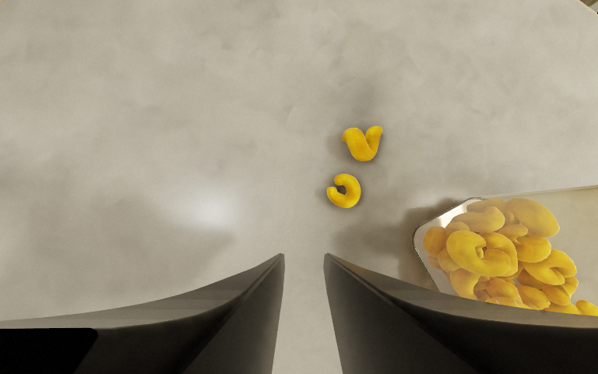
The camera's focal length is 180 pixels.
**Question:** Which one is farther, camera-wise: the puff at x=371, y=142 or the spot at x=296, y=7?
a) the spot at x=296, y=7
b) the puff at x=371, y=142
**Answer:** a) the spot at x=296, y=7

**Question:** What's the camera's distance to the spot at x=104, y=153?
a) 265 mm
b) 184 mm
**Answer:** b) 184 mm

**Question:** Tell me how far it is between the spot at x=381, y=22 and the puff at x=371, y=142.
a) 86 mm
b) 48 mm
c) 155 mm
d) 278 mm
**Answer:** c) 155 mm

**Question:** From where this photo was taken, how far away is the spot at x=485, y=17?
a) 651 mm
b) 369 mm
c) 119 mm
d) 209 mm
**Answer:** d) 209 mm

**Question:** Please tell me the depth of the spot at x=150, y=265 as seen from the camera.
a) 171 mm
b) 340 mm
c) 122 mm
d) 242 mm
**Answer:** a) 171 mm

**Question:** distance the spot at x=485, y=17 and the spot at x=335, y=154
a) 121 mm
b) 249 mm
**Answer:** b) 249 mm

